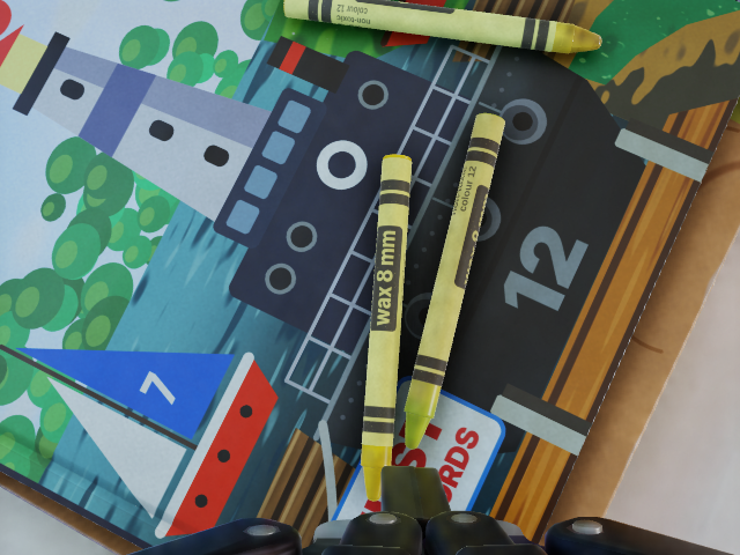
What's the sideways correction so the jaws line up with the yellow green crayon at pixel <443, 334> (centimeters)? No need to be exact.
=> 1cm right, roughly.
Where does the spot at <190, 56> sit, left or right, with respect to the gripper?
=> For the spot at <190, 56>, it's left.
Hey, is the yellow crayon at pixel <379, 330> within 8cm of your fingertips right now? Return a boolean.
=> True
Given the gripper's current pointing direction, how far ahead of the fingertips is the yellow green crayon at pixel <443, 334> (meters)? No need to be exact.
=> 0.04m more.
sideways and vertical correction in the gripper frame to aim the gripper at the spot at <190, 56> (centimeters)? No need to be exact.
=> Go 6cm left and 11cm up.
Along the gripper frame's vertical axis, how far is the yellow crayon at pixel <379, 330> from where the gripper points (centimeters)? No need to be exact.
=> You'd move 4cm up.
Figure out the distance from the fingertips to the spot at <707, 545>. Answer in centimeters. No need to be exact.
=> I'd put it at 14cm.
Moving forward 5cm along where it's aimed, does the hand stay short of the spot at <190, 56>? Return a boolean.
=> True
